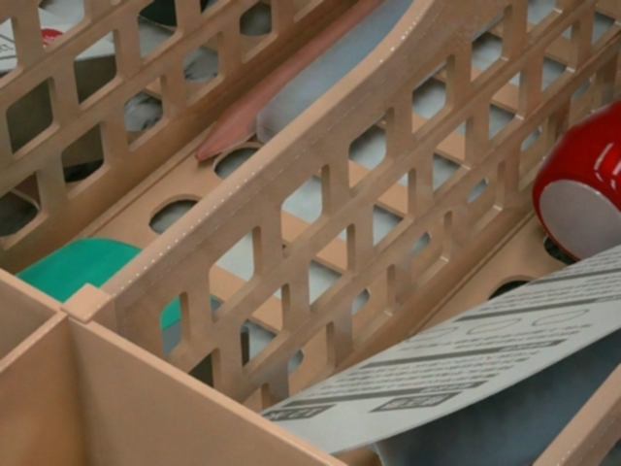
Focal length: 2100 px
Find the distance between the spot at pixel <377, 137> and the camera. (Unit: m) 0.517 meters.
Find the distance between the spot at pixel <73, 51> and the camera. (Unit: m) 0.454 meters.
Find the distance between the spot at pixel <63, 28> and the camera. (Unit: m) 0.501 meters.
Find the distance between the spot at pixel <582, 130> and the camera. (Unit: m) 0.461 meters.
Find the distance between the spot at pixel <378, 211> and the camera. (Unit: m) 0.497 meters.
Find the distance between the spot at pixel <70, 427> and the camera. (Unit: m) 0.364 meters.
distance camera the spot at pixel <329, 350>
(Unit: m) 0.432 meters.
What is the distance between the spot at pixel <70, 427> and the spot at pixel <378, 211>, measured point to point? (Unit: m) 0.150 meters.
